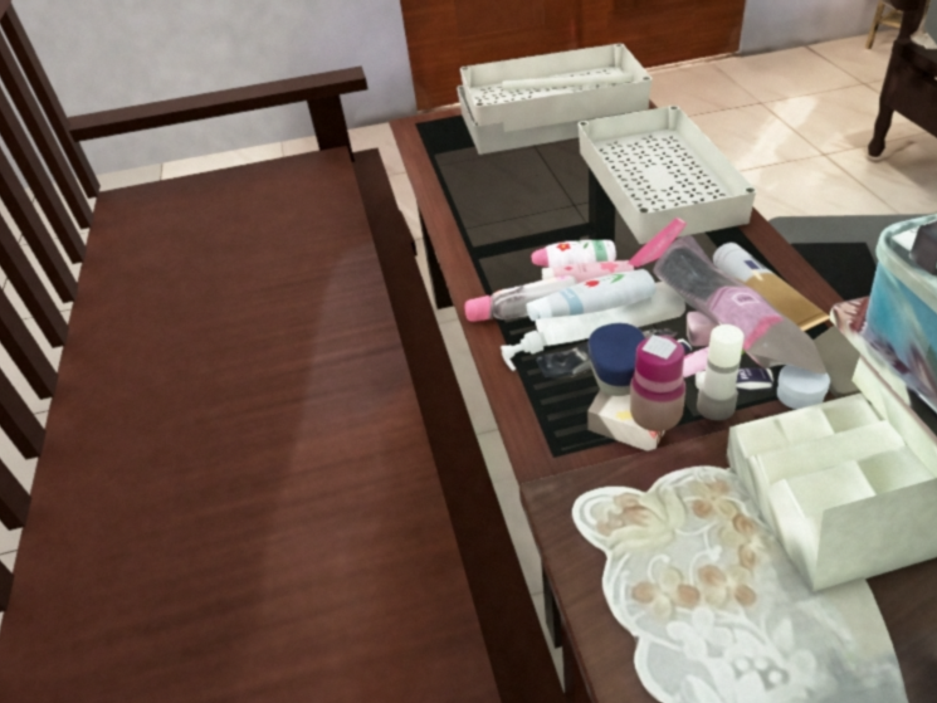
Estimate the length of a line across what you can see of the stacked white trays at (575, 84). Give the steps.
True span ≈ 34.2 cm
Edge pixels: (467, 101), (648, 74)
Apparent span = sqrt((648 - 467)^2 + (101 - 74)^2) = 183 px
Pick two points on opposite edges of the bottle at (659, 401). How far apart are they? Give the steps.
True span ≈ 5.8 cm
Edge pixels: (630, 400), (684, 403)
Apparent span = sqrt((684 - 630)^2 + (403 - 400)^2) = 54 px
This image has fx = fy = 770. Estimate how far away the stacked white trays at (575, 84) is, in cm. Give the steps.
Distance = focal length * true span / apparent span = 770 * 34.2 / 183 = 143.9 cm
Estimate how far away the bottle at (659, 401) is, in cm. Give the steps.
Distance = focal length * true span / apparent span = 770 * 5.8 / 54 = 82.7 cm
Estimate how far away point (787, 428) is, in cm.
80.9
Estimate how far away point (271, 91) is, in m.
1.590
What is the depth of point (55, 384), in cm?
117.9
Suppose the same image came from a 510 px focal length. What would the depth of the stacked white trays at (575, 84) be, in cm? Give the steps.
Distance = focal length * true span / apparent span = 510 * 34.2 / 183 = 95.3 cm
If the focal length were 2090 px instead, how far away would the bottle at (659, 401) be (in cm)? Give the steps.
Distance = focal length * true span / apparent span = 2090 * 5.8 / 54 = 224.5 cm
